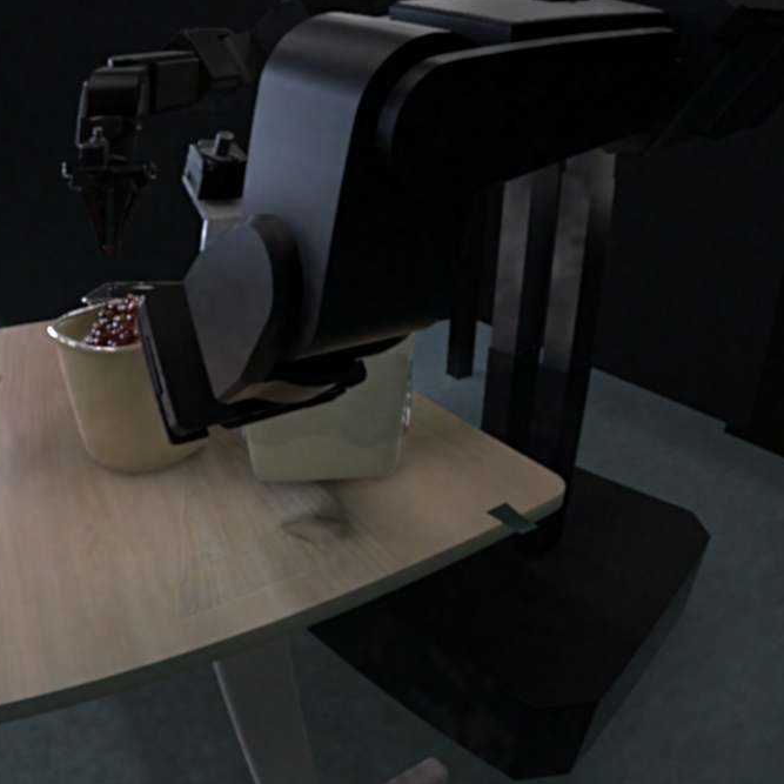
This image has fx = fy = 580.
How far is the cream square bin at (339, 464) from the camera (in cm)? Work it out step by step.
Physical span ≈ 13.2 cm
Edge pixels: (251, 460), (398, 453)
Span in pixels = √((398 - 251)² + (460 - 453)²) = 147 px
Distance from the camera = focal length · physical span / span in pixels = 580 · 13.2 / 147 = 52.1 cm
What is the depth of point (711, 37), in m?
0.206
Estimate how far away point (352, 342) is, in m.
0.189
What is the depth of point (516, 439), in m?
0.957
